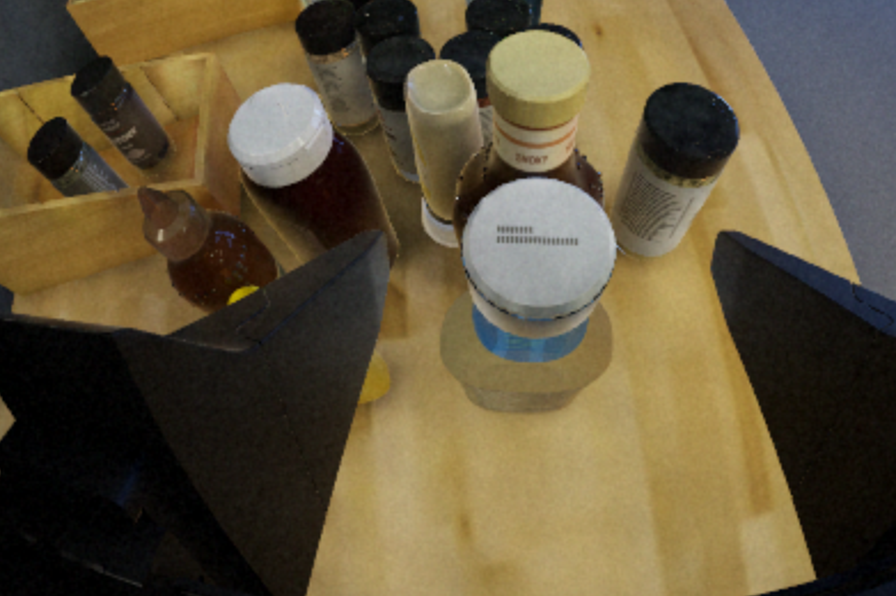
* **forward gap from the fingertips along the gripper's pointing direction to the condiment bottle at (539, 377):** 5.5 cm
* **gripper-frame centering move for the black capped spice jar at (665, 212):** right by 8.5 cm and down by 6.9 cm
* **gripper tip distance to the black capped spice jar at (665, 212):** 20.6 cm
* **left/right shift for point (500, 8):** left by 1.3 cm
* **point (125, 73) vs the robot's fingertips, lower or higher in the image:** higher
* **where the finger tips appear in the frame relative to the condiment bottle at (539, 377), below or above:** above
